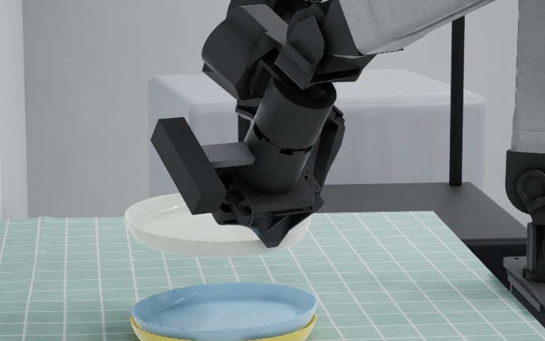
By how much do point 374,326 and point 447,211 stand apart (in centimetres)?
92.4

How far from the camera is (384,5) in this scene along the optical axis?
50.33 inches

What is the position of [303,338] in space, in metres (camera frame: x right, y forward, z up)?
(0.030, 1.553, -0.161)

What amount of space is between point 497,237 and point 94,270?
0.70m

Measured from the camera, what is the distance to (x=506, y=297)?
174.3cm

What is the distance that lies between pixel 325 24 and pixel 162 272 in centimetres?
62.5

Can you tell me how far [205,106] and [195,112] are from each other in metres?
0.02

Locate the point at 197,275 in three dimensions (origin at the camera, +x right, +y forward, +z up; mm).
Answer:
(-85, 1844, -120)

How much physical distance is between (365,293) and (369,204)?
835mm

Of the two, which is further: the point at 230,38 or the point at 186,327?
the point at 186,327

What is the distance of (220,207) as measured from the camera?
4.598 feet

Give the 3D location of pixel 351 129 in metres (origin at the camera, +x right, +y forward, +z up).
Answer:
(0.143, 2.922, 0.074)

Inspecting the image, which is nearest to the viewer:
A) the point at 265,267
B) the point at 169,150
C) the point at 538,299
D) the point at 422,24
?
the point at 422,24

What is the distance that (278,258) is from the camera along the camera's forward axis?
1.93m

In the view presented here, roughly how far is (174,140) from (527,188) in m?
0.49

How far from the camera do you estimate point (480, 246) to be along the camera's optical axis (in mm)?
2321

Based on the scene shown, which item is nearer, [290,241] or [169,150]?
[169,150]

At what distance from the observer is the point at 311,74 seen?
1316mm

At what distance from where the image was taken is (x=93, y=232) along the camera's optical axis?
2082 mm

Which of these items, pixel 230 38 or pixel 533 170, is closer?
pixel 230 38

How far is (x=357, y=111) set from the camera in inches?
114.93

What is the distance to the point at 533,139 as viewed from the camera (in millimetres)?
1701

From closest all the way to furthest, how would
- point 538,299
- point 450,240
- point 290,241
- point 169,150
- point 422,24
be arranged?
1. point 422,24
2. point 169,150
3. point 290,241
4. point 538,299
5. point 450,240
